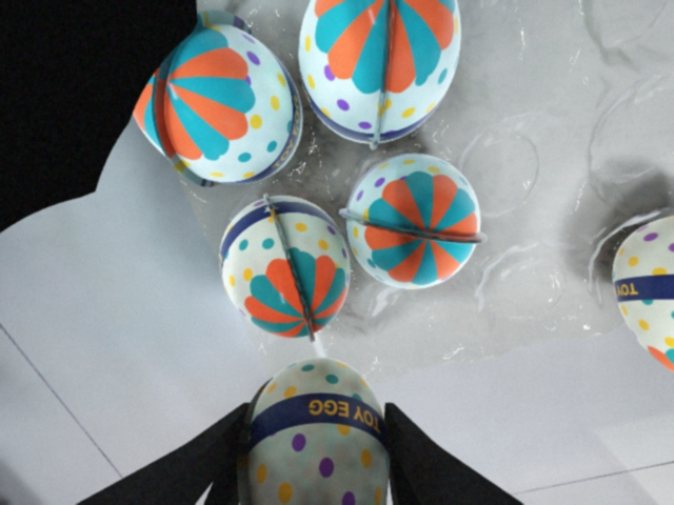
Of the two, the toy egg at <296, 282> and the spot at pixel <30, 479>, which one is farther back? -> The spot at pixel <30, 479>
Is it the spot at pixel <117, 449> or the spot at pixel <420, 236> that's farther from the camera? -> The spot at pixel <117, 449>
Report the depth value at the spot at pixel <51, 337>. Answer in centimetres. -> About 17.2 centimetres
